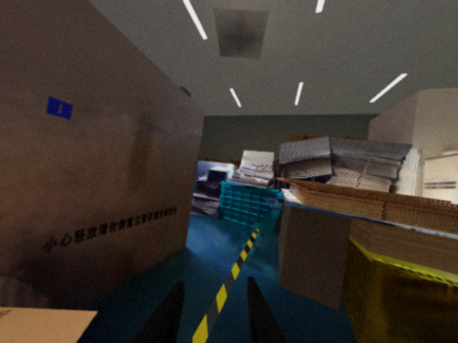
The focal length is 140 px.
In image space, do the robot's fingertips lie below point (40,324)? no
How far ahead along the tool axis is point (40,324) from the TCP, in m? 0.085m
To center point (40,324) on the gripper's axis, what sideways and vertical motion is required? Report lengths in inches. left by 11.8in, then down by 8.2in
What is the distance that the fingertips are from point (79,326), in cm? 34.8cm
